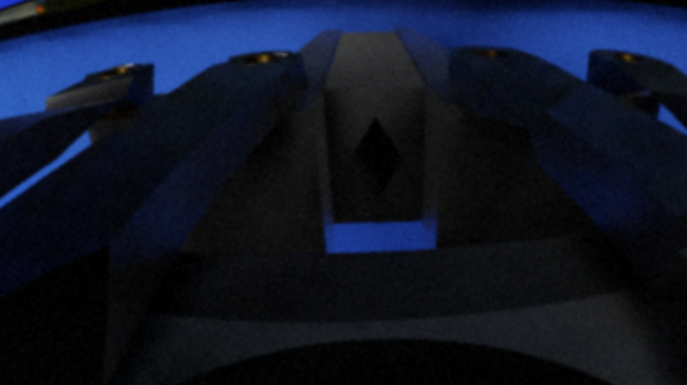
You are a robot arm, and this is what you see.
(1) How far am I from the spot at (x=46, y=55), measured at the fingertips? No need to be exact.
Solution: About 0.14 m.
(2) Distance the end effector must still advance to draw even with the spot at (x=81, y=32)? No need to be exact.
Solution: About 0.03 m.
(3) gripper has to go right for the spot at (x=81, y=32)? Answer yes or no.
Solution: No.
